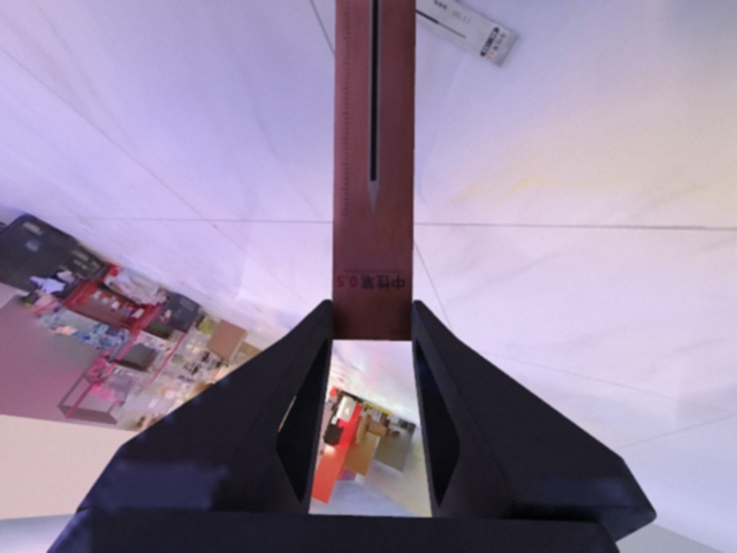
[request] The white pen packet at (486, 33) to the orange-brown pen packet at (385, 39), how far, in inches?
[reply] Estimated: 10.8 inches.
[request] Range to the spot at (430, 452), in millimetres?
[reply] It's 86 millimetres away.
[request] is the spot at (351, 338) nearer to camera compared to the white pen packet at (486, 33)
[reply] Yes.
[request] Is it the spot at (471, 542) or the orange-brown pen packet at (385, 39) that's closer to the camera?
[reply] the spot at (471, 542)
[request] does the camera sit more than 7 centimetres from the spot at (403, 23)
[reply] Yes.
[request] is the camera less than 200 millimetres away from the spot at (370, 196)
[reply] Yes.
